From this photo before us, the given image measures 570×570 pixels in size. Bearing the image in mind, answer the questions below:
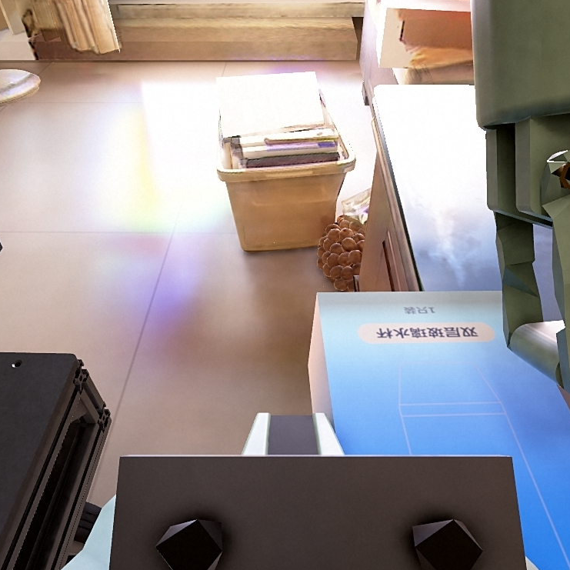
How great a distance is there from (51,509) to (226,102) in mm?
953

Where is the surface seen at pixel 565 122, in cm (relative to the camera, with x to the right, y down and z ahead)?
(6.0, -3.5, 9.9)

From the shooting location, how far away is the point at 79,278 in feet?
3.628

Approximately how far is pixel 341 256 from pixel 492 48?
930 millimetres

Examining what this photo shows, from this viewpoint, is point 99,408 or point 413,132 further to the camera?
point 99,408

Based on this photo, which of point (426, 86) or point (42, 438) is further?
point (426, 86)

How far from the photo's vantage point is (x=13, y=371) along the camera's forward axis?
483 mm

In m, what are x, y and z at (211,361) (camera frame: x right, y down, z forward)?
(-0.146, 0.154, 0.930)

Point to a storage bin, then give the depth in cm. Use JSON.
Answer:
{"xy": [286, 117], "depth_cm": 108.9}

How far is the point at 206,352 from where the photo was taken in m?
0.946

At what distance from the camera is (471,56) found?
93.4 centimetres

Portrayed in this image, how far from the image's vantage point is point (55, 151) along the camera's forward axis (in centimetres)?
154.2

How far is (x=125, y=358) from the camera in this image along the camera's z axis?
0.939 m

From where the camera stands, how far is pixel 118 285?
1.089 meters

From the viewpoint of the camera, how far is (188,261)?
1.144 m

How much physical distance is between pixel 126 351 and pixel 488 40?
943 millimetres

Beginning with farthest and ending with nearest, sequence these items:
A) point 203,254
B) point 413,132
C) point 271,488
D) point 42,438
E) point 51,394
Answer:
point 203,254 > point 413,132 > point 51,394 > point 42,438 > point 271,488

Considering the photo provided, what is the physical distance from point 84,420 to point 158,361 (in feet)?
1.263
